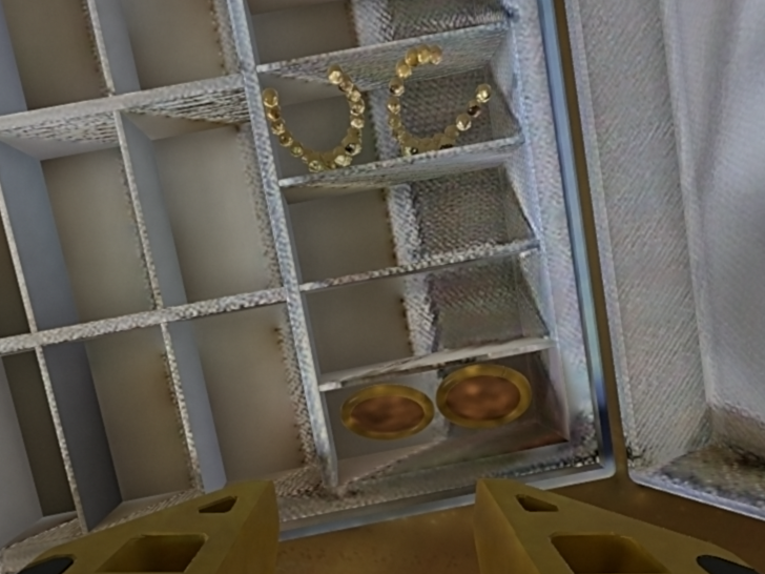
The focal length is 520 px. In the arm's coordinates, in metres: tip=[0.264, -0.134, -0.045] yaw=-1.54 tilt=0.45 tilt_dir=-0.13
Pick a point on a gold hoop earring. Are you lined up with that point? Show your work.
Gold hoop earring: pixel (396, 88)
Going straight down, the gripper lands at: (358, 432)
Offset right in the image ≈ 0.011 m
Offset up in the image ≈ 0.084 m
Image right, in the arm's axes = (cos(yaw), sin(yaw)) = (cos(-1.54), sin(-1.54)) = (0.031, -1.000)
Image up, in the arm's axes = (-sin(yaw), cos(yaw)) = (1.000, 0.031)
Move = offset right · image right + offset up · image up = 0.011 · (0.031, -1.000) + 0.084 · (1.000, 0.031) = (0.084, -0.008) m
Goal = tip + move = (0.264, -0.134) + (0.084, -0.008) = (0.348, -0.142) m
Distance to move = √(0.084² + (-0.008)²) = 0.084 m
Lined up (within 0.02 m)? 0.084 ≥ 0.02, so no
